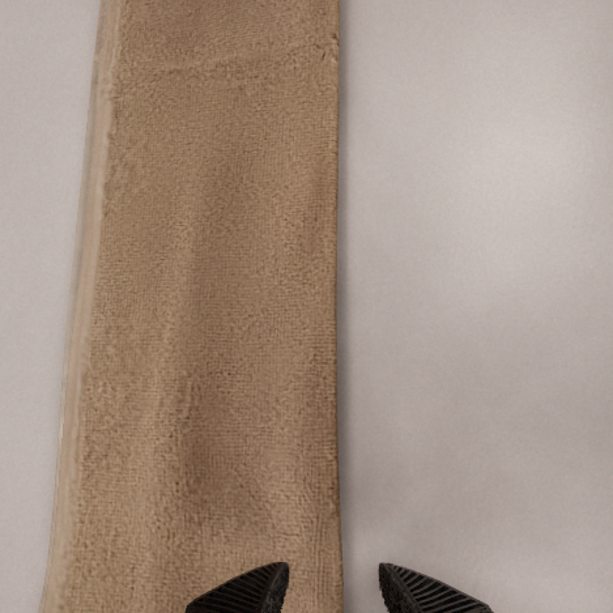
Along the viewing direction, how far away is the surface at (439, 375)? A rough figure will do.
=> 19 cm
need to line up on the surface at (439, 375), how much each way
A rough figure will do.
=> 6 cm right, 9 cm up
